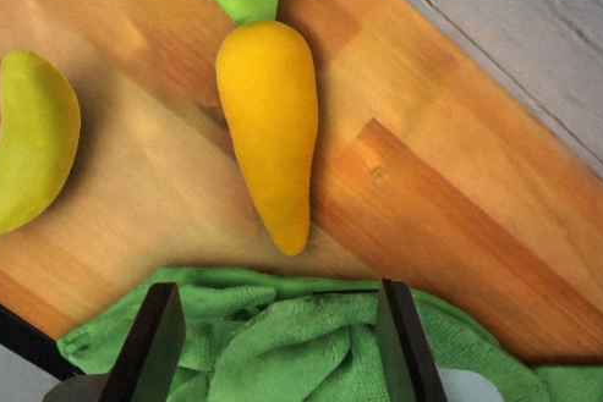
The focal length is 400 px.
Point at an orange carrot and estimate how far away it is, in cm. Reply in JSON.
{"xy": [266, 92], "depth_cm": 15.7}
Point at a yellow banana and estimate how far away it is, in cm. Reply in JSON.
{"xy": [11, 190], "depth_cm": 16.9}
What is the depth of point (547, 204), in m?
0.204
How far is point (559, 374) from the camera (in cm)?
21.3
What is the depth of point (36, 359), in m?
0.731
